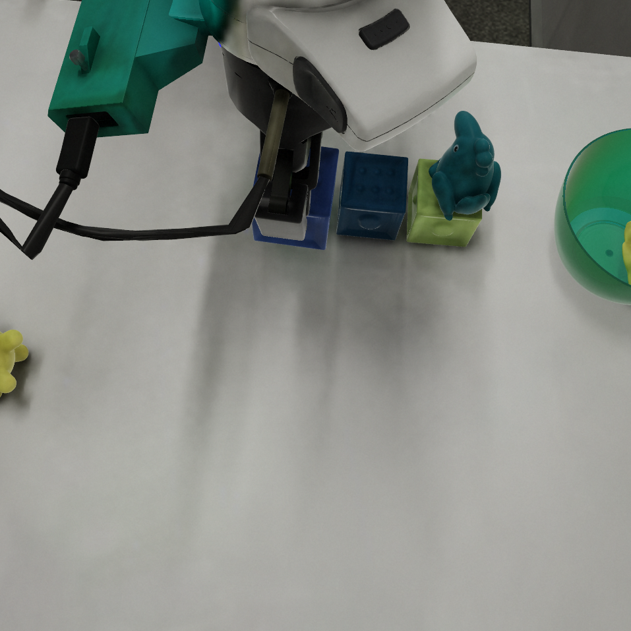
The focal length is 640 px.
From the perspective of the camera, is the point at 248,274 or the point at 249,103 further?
the point at 248,274

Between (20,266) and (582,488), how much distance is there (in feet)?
1.66

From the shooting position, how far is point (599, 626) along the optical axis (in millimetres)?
472

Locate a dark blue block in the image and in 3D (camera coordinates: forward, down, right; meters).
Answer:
[373,202], at (0.526, -0.093, 0.048)

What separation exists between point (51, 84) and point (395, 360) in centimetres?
42.5

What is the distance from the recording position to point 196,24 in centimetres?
28.3

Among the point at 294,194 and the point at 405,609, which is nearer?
the point at 294,194

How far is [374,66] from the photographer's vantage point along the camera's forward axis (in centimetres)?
24.6

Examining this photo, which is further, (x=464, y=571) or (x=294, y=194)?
(x=464, y=571)

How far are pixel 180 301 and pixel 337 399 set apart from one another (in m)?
0.16

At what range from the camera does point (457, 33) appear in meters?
0.26

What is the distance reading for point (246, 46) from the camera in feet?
0.88

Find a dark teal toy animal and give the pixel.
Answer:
(460, 192)

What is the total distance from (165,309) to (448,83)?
35.4 cm

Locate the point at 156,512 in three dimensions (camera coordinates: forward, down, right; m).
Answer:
(0.490, 0.151, -0.122)

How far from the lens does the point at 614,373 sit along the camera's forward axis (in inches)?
21.19

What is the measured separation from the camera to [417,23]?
0.25 metres

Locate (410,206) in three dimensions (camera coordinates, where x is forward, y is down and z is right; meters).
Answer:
(0.578, -0.099, 0.086)

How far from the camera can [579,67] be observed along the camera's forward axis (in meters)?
0.65
